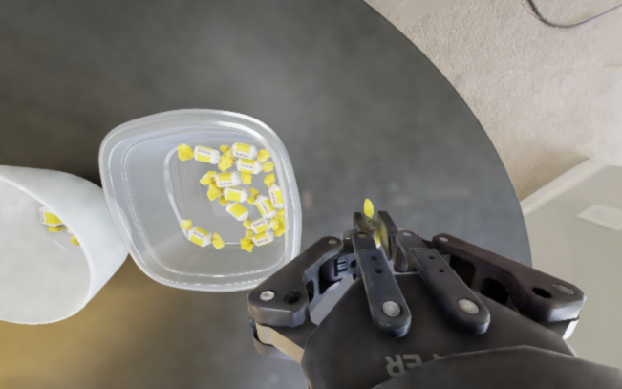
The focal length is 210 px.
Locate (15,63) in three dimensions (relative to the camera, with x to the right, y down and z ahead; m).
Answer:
(-0.280, -0.125, 0.247)

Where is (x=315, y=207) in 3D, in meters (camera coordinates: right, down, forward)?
(0.011, 0.017, 0.252)

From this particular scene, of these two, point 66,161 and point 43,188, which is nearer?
point 43,188

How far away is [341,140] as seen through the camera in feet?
0.748

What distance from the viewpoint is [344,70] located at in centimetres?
21.0

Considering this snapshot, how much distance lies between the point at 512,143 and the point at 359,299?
1.198 metres

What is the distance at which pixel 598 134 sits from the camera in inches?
31.06

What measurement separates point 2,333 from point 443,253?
612mm

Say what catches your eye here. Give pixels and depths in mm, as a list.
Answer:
- sweet [206, 179]: 244 mm

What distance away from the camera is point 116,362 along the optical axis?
362 mm

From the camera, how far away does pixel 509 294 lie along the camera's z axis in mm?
79

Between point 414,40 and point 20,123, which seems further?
point 414,40

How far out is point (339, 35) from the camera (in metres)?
0.203

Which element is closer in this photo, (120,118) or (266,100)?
(266,100)

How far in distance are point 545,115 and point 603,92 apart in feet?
0.747

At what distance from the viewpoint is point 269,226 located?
0.821 feet

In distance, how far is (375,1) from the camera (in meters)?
0.794

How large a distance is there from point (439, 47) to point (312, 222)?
95.7 centimetres
